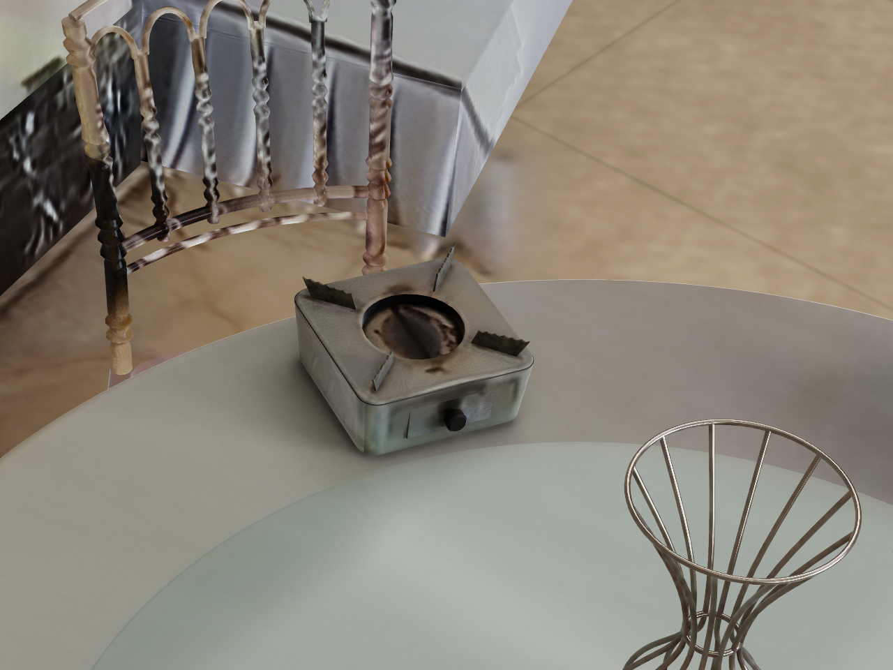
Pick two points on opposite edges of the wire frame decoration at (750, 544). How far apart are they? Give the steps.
Physical span ≈ 12.9 cm
Opposite edges: (652, 544), (853, 545)
Apparent span = sqrt((853 - 652)^2 + (545 - 544)^2) = 201 px
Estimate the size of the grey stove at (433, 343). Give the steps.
Physical span ≈ 19.1 cm
Opposite edges: (309, 373), (509, 325)
Apparent span = sqrt((509 - 309)^2 + (373 - 325)^2) = 206 px
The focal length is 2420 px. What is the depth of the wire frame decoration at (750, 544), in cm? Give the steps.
Distance from the camera = focal length * physical span / apparent span = 2420 * 12.9 / 201 = 155.3 cm
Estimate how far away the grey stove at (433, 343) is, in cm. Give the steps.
Distance from the camera = focal length * physical span / apparent span = 2420 * 19.1 / 206 = 224.4 cm
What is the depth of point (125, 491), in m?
2.123
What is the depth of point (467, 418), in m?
2.197
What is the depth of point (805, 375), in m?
2.330
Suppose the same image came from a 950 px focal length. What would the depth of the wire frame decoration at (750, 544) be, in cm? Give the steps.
Distance from the camera = focal length * physical span / apparent span = 950 * 12.9 / 201 = 61.0 cm
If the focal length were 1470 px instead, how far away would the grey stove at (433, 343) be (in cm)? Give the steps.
Distance from the camera = focal length * physical span / apparent span = 1470 * 19.1 / 206 = 136.3 cm
